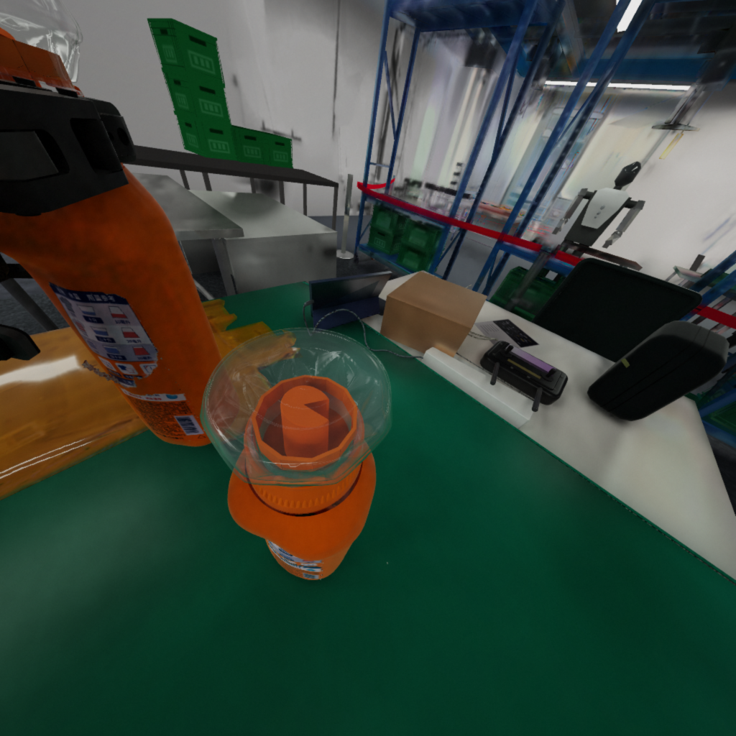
1. How far is the cardboard box located at 430,322 from me, looking through this camera?
About 54.8 centimetres.
2. Is the spot at pixel 154,290 further away from the camera than the black electronic controller located at 540,373? Write 1 for yes and 0 for no.
0
3. Checking: how far is the spot at pixel 218,686 from my camera right now?
Maybe 20.1 centimetres.
